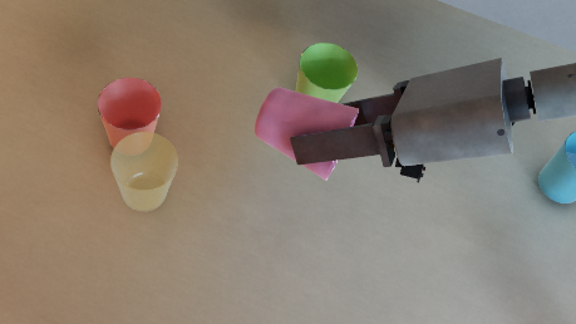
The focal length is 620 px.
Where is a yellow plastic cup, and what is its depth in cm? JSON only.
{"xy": [151, 175], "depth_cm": 77.4}
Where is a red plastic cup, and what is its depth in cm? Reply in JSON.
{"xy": [132, 108], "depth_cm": 79.4}
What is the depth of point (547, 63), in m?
0.939
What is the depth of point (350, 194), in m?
0.793
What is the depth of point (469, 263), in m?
0.759
